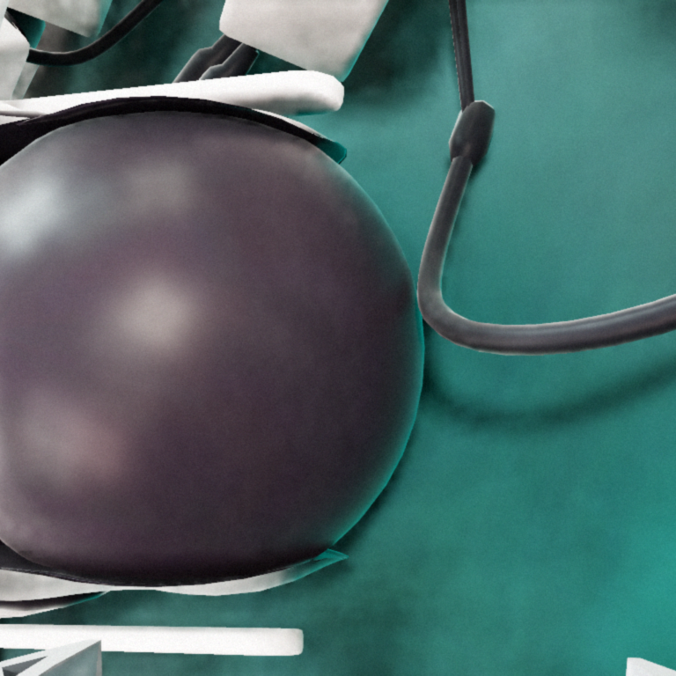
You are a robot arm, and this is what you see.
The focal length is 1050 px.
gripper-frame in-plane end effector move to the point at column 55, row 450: Left 4.9 centimetres, then up 1.1 centimetres
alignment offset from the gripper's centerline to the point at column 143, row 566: Left 3.8 centimetres, then down 1.1 centimetres
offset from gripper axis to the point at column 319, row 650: Left 1.2 centimetres, then down 4.9 centimetres
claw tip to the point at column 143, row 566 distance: 6.9 centimetres
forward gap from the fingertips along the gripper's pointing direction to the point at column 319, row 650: 10.4 centimetres
